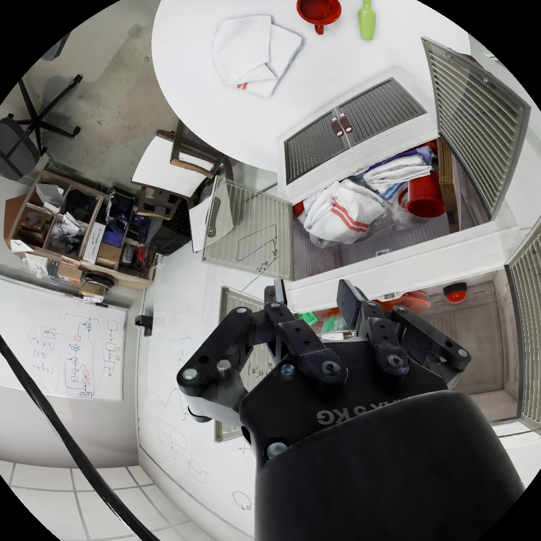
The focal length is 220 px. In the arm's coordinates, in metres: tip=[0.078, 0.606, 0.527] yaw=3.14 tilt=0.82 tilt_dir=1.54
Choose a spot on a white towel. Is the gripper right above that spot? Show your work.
White towel: at (334, 220)
Where the gripper would land: (283, 60)
Error right in the picture ≈ 0.125 m
Error up in the picture ≈ -0.249 m
Picture right, in the arm's axes = (cos(yaw), sin(yaw)) = (cos(3.14), sin(3.14)) = (-1.000, 0.002)
Picture up, in the arm's axes = (-sin(yaw), cos(yaw)) = (-0.002, -1.000)
Move = error right * picture right + error up * picture up = 0.125 * (-1.000, 0.002) + (-0.249) * (-0.002, -1.000) = (-0.125, 0.249) m
Target = tip + move = (0.078, 0.606) + (-0.125, 0.249) = (-0.047, 0.855) m
Distance to move = sqrt((-0.125)^2 + 0.249^2) = 0.279 m
Lined up (within 0.02 m)? 0.279 >= 0.02, so no
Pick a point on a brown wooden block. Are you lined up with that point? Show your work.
Brown wooden block: at (445, 156)
Where the gripper would land: (283, 60)
Error right in the picture ≈ 0.272 m
Error up in the picture ≈ -0.002 m
Picture right, in the arm's axes = (cos(yaw), sin(yaw)) = (cos(3.14), sin(3.14)) = (-1.000, 0.002)
Picture up, in the arm's axes = (-sin(yaw), cos(yaw)) = (-0.002, -1.000)
Move = error right * picture right + error up * picture up = 0.272 * (-1.000, 0.002) + (-0.002) * (-0.002, -1.000) = (-0.272, 0.003) m
Target = tip + move = (0.078, 0.606) + (-0.272, 0.003) = (-0.194, 0.609) m
Distance to move = sqrt((-0.272)^2 + 0.003^2) = 0.272 m
Lined up (within 0.02 m)? 0.272 >= 0.02, so no
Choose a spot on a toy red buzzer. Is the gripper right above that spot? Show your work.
Toy red buzzer: at (455, 295)
Where the gripper would land: (283, 60)
Error right in the picture ≈ 0.386 m
Error up in the picture ≈ -0.189 m
Picture right, in the arm's axes = (cos(yaw), sin(yaw)) = (cos(3.14), sin(3.14)) = (-1.000, 0.002)
Picture up, in the arm's axes = (-sin(yaw), cos(yaw)) = (-0.002, -1.000)
Move = error right * picture right + error up * picture up = 0.386 * (-1.000, 0.002) + (-0.189) * (-0.002, -1.000) = (-0.386, 0.190) m
Target = tip + move = (0.078, 0.606) + (-0.386, 0.190) = (-0.308, 0.796) m
Distance to move = sqrt((-0.386)^2 + 0.190^2) = 0.430 m
Lined up (within 0.02 m)? 0.430 >= 0.02, so no
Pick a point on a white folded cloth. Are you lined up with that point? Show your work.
White folded cloth: at (391, 171)
Where the gripper would land: (283, 60)
Error right in the picture ≈ 0.214 m
Error up in the picture ≈ -0.102 m
Picture right, in the arm's axes = (cos(yaw), sin(yaw)) = (cos(3.14), sin(3.14)) = (-1.000, 0.002)
Picture up, in the arm's axes = (-sin(yaw), cos(yaw)) = (-0.002, -1.000)
Move = error right * picture right + error up * picture up = 0.214 * (-1.000, 0.002) + (-0.102) * (-0.002, -1.000) = (-0.214, 0.102) m
Target = tip + move = (0.078, 0.606) + (-0.214, 0.102) = (-0.136, 0.708) m
Distance to move = sqrt((-0.214)^2 + 0.102^2) = 0.237 m
Lined up (within 0.02 m)? 0.237 >= 0.02, so no
